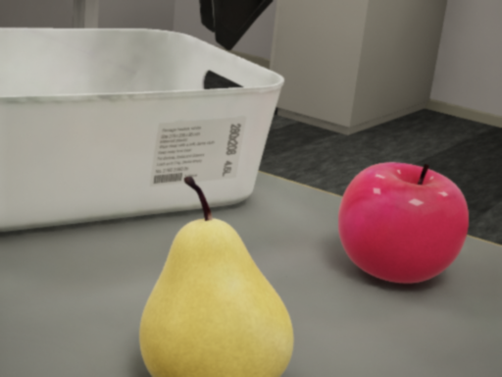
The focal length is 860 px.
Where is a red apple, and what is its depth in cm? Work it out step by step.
Pixel: (380, 211)
Endpoints: (338, 222), (468, 222)
Apparent span = 468 - 338 = 130 px
True span ≈ 8.0 cm
Distance from the camera = focal length · true span / apparent span = 860 · 8.0 / 130 = 52.9 cm
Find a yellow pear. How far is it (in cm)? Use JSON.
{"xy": [227, 312], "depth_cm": 37.7}
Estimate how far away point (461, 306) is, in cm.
53.1
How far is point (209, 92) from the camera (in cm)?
58.0
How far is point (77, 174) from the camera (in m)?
0.56
